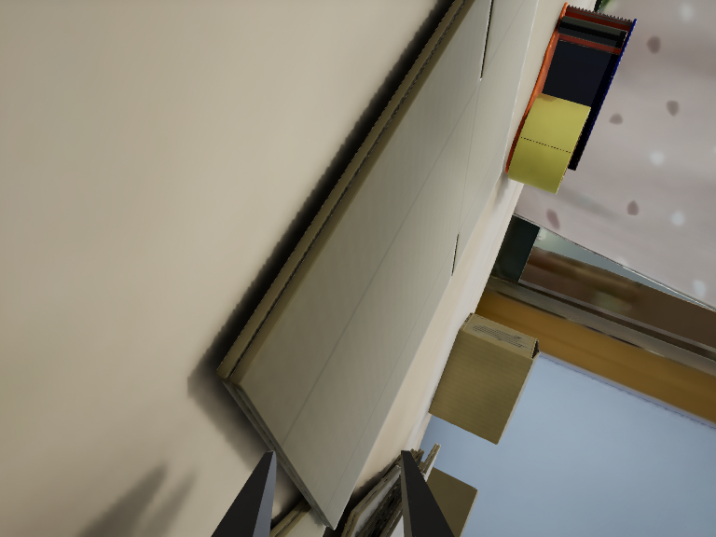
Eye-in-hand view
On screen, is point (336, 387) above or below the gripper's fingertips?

Above.

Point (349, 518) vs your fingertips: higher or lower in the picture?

Lower.

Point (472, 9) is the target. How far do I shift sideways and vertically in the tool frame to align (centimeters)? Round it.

Right by 4 cm, up by 8 cm.

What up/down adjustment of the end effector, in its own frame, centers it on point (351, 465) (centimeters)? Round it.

Down by 12 cm.

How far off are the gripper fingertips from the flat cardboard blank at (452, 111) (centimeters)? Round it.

Approx. 14 cm.

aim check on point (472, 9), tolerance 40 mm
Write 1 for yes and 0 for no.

0

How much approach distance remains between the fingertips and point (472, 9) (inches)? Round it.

Approx. 5 in.

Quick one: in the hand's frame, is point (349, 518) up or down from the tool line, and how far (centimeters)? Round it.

Down by 24 cm.

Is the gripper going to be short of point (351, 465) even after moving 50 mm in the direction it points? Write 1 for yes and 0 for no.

1

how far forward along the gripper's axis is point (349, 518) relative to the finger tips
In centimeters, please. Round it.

Approx. 19 cm.

